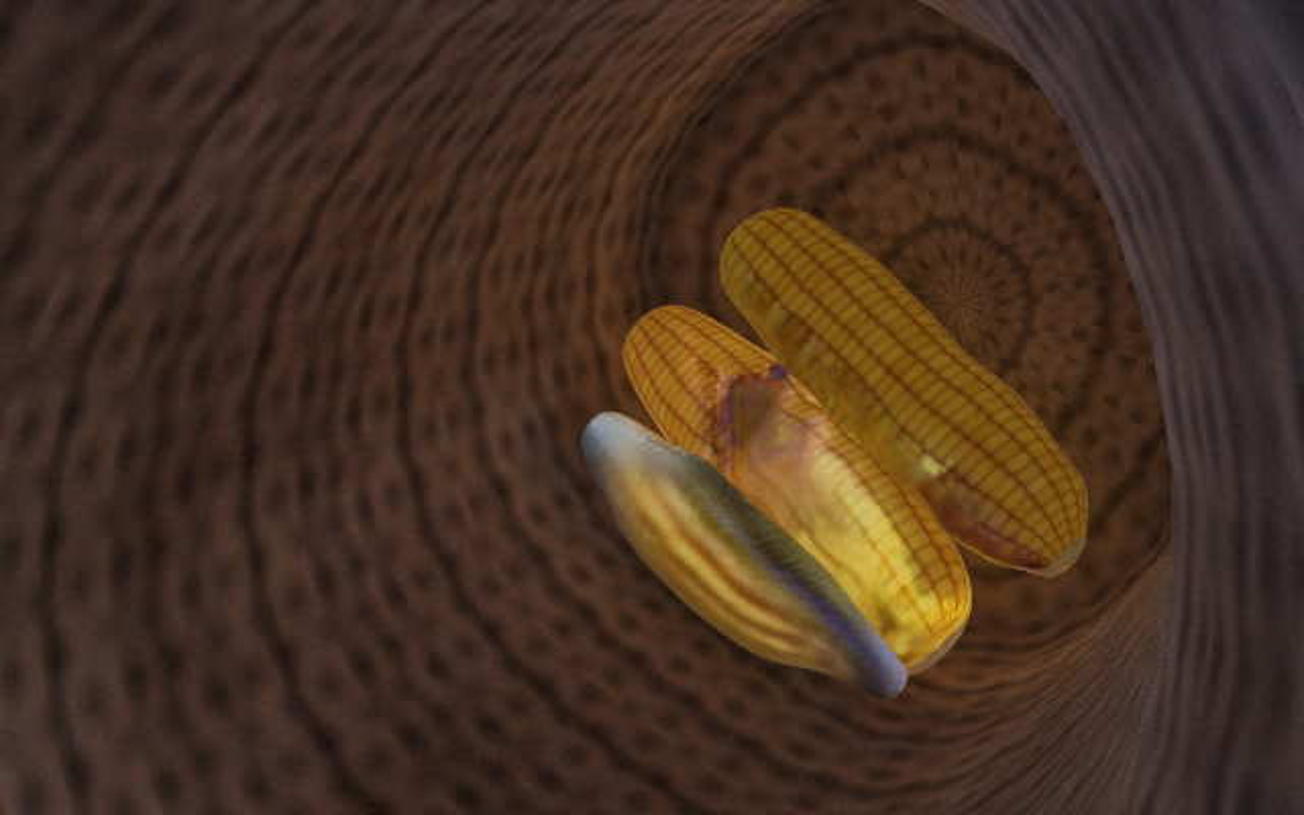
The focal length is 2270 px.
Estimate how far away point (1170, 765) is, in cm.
39.7
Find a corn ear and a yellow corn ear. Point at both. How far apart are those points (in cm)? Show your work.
Corn ear: at (734, 534), depth ≈ 77.1 cm
Yellow corn ear: at (1042, 516), depth ≈ 74.8 cm
Offset in the image plane ≈ 10.1 cm
Depth offset = 77.1 - 74.8 = 2.3 cm
Total distance = sqrt(offset in the image plane^2 + depth offset^2) = sqrt(10.1^2 + 2.3^2) = 10.4 cm
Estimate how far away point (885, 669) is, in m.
0.751
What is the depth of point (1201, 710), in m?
0.381
